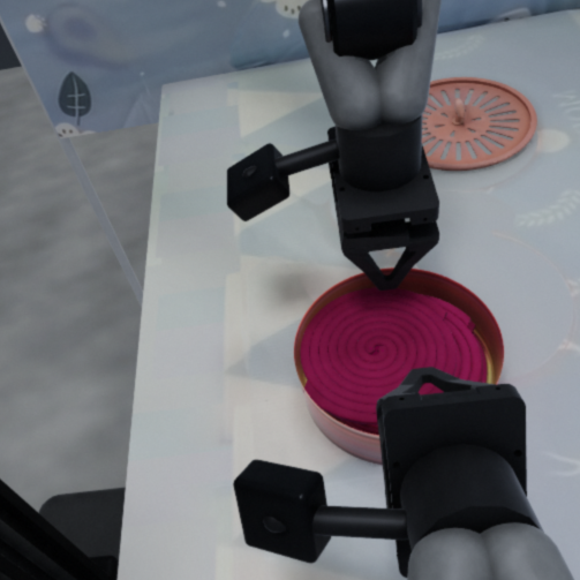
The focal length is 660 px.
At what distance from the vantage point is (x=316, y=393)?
49.5 centimetres

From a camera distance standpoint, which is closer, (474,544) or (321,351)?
(474,544)

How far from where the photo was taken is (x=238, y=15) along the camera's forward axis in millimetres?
839

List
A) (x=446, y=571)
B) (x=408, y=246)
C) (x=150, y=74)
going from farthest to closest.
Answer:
(x=150, y=74)
(x=408, y=246)
(x=446, y=571)

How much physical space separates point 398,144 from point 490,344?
19.0 cm

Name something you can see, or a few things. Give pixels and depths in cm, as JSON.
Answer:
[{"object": "pink slotted lid", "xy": [465, 122], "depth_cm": 74.8}]

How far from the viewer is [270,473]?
1.064 ft

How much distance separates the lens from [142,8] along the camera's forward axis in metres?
0.823

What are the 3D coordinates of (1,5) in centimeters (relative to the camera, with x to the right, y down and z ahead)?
(-35.1, -34.7, 80.7)

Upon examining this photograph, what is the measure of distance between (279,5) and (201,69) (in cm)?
13.3

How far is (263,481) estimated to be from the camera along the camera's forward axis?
0.319 metres

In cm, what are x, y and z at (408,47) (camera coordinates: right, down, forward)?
(7.1, -14.6, 40.6)

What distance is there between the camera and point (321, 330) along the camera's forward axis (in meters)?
0.533

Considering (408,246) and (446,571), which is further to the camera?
(408,246)

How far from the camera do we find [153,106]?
92.6cm

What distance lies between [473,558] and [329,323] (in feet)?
0.954

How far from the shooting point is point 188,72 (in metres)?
0.890

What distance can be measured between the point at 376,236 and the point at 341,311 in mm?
104
